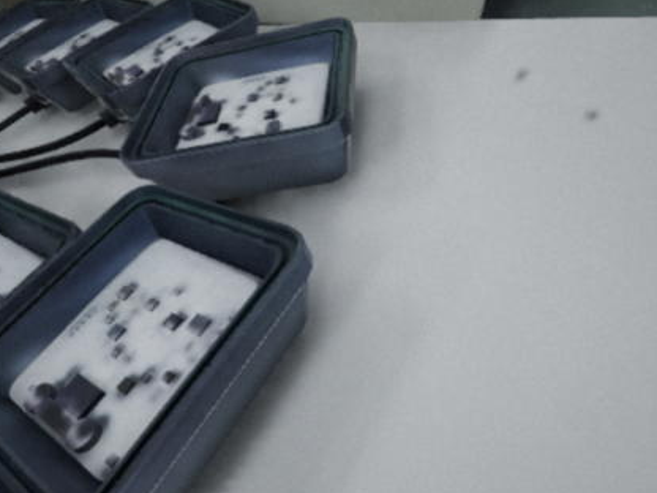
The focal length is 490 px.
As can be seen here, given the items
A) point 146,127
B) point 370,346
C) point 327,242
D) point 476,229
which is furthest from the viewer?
point 146,127

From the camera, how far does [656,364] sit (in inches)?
6.11

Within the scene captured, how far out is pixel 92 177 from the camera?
1.087 feet

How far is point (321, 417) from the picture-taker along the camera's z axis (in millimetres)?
178

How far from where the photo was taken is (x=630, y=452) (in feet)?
0.467

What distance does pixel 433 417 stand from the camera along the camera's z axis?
16.6 cm

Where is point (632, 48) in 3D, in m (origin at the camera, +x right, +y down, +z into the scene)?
(0.162, -0.105, 0.254)

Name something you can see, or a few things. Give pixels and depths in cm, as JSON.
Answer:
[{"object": "dark blue housing", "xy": [292, 105], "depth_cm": 26.6}]

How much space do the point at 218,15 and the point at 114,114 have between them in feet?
0.347

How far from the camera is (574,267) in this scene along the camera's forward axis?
0.606 feet

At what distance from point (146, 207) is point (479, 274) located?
149 mm

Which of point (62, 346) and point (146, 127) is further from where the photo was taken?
point (146, 127)

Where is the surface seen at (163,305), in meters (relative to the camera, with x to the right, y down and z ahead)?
(-0.066, 0.024, 0.198)

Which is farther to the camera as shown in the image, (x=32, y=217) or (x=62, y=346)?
(x=32, y=217)

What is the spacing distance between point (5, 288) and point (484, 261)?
0.718 ft

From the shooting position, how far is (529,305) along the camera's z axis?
18.1 cm

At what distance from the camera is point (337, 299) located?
209 mm

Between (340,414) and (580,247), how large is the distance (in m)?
0.112
